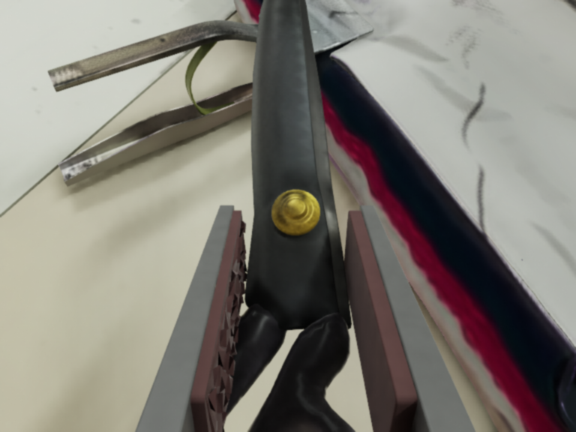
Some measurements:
the surface at column 537, row 392 gripper-relative location (mm) ... right: 98; down: 85; forward: 18
fingertips to the surface at column 441, row 240 along approach axis (mm) ... 76
side offset from the fingertips to the metal clamp at pixel column 139, row 142 (mm) ... left: 95
the metal clamp at pixel column 139, row 142 along-axis offset from the jaw tips (mm) ... 157
jaw tips to the surface at column 162, row 139 forward along the approach axis (mm) ... 166
gripper lateral delta to the surface at column 441, row 240 (mm) ... right: 72
